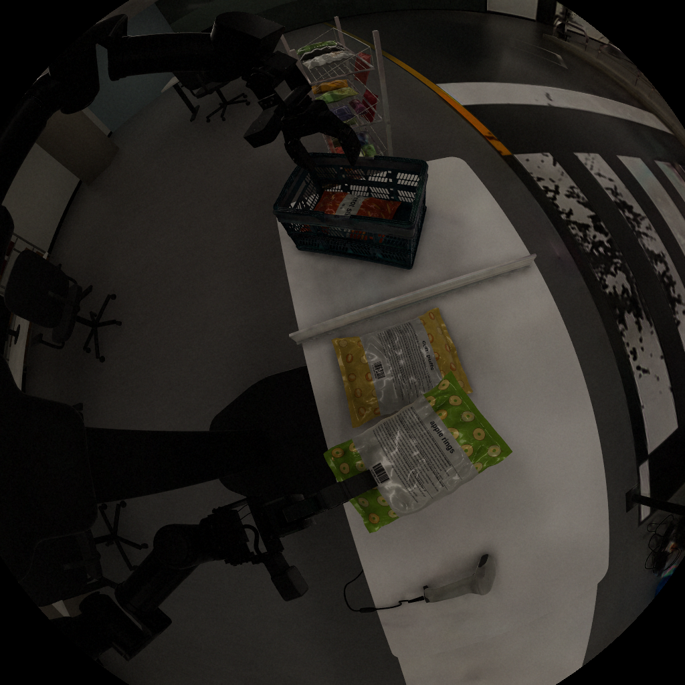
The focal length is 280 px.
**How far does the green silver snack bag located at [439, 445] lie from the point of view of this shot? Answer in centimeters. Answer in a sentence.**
That's 33.2 cm.

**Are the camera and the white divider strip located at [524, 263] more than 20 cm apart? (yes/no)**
Yes

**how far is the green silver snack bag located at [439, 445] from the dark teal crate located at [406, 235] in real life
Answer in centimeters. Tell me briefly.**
37.0 cm

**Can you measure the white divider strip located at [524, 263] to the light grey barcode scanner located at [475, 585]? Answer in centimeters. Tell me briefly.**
About 69.9 cm, straight-line.

